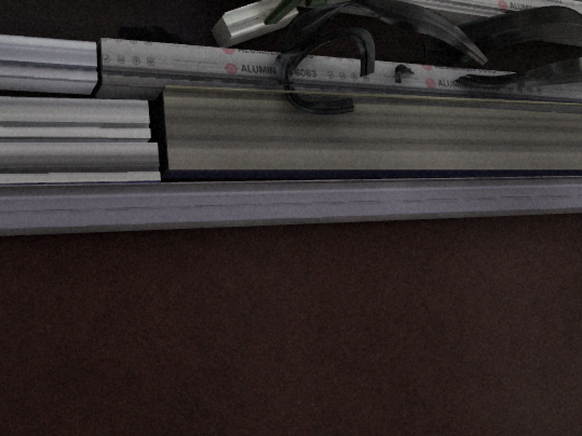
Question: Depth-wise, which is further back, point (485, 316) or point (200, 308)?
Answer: point (485, 316)

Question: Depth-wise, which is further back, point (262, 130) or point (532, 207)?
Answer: point (532, 207)

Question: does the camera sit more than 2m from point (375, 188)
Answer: no

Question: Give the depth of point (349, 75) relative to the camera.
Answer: 1.128m

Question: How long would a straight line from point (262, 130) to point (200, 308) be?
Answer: 0.250m

